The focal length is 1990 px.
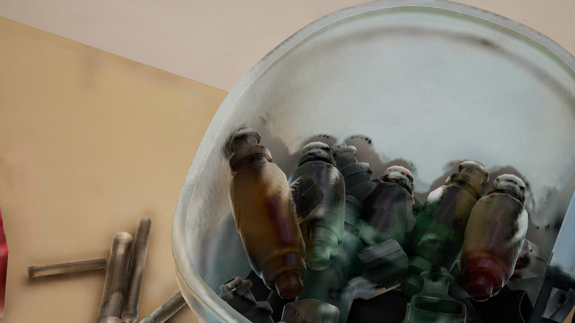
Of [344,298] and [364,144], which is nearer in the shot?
[344,298]

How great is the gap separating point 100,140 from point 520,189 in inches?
7.04

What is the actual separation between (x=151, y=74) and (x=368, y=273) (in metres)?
0.19

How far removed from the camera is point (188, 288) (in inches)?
23.02

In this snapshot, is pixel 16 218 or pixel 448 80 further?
pixel 16 218

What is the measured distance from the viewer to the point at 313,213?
64.4cm

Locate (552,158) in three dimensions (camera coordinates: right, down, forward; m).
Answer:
(0.091, -0.001, 0.678)

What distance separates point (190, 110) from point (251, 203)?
17.1 centimetres

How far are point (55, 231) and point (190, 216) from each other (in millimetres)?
143

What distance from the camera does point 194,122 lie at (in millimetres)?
783

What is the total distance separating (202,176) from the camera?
61.8 cm

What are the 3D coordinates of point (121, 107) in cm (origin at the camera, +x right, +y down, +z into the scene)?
(-6.6, -2.1, 78.5)

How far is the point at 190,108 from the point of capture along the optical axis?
789 millimetres

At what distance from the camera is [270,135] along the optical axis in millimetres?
673

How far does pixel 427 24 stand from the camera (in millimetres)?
682

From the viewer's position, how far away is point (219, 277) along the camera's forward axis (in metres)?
0.68

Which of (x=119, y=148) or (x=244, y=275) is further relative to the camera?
(x=119, y=148)
